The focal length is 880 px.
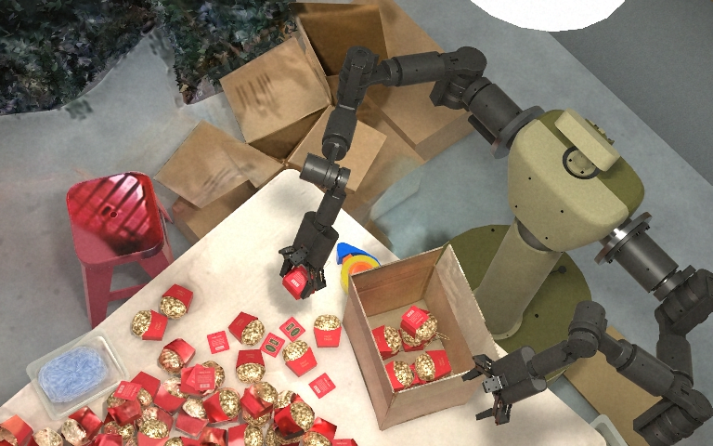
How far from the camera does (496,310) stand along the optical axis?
2659 mm

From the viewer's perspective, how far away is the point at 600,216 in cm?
197.8

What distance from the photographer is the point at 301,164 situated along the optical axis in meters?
3.019

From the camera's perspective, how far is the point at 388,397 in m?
2.050

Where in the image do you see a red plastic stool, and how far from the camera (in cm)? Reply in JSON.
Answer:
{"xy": [130, 216], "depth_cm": 282.7}

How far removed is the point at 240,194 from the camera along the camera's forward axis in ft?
10.515

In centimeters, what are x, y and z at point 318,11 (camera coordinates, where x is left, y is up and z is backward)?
(14.5, 81.7, -341.2)

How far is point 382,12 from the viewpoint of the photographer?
3.586 meters

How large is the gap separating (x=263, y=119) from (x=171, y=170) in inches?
15.13

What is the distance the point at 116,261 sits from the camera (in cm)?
276.8

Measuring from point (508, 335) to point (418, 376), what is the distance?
59.4cm

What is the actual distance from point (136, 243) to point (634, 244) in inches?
60.38

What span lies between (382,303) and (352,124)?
1.864 feet

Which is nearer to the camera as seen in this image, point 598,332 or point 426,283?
point 598,332

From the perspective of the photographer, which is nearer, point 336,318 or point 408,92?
point 336,318

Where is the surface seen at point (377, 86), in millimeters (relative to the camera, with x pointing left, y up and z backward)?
(-81, 526, -3409)

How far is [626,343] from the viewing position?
170.6 centimetres

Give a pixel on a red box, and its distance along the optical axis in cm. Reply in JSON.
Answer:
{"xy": [250, 401], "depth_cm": 216.9}

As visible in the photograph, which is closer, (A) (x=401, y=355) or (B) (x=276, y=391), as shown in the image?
(B) (x=276, y=391)
